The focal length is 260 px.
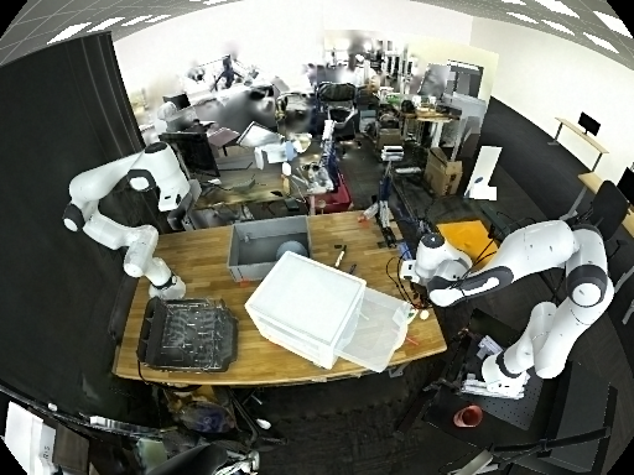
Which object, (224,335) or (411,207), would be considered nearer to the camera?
(224,335)

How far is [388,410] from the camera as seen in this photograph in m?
1.371

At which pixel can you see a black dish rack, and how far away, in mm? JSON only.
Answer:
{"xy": [175, 330], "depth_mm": 995}

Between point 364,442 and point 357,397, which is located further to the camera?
point 357,397

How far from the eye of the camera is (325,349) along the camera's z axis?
70.1cm

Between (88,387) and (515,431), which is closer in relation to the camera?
(515,431)

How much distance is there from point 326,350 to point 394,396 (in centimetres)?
113.3

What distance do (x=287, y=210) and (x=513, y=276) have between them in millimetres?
2371

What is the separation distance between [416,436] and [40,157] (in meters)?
2.446

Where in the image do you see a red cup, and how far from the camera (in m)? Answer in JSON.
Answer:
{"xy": [467, 413], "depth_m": 0.717}

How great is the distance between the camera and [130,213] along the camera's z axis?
4.146 ft

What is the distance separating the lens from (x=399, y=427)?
1.218 m

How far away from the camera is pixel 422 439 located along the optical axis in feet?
3.930

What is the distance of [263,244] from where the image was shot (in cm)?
136.7

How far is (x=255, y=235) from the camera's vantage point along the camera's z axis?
1.386 meters

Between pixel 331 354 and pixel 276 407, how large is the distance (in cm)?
106.9

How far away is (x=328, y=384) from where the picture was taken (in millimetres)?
1523

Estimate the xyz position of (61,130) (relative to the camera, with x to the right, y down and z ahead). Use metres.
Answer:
(-1.121, -0.470, 0.658)

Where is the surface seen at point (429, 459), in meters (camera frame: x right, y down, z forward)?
(0.711, 1.411, 1.094)
